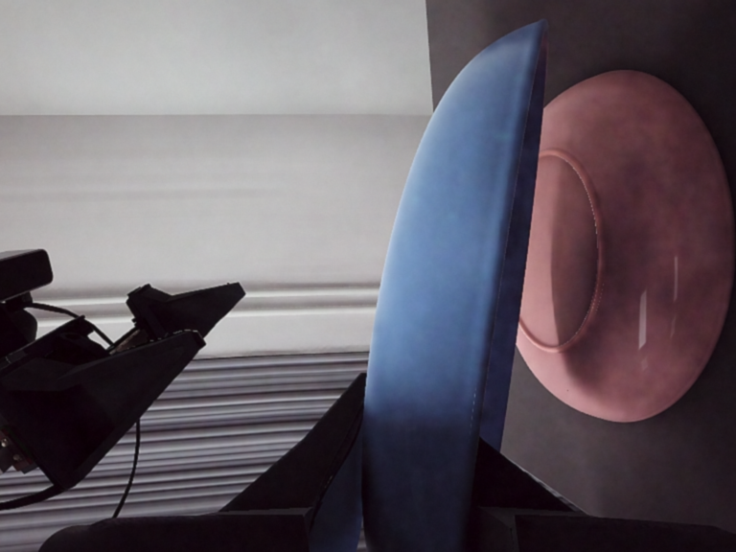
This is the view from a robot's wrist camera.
What's the distance from my viewpoint to the blue plate @ x=471, y=180? Answer: About 0.075 m.
Is pixel x=595, y=50 more in the foreground than pixel x=37, y=374? Return a boolean. Answer: False
What depth does the camera see pixel x=597, y=507 at? Answer: About 0.264 m.
Say which is nearer to the lens: pixel x=669, y=299 or pixel x=58, y=333. Answer: Pixel x=669, y=299.
Guess how far pixel x=552, y=202 is from the lens. Answer: About 0.248 m.
Please estimate how far pixel x=37, y=374 lies from the blue plate @ x=471, y=180. Answer: About 0.217 m.
For the log: distance between pixel x=632, y=443 and pixel x=669, y=299? Answer: About 0.097 m.
distance camera pixel x=632, y=443 Answer: About 0.229 m.
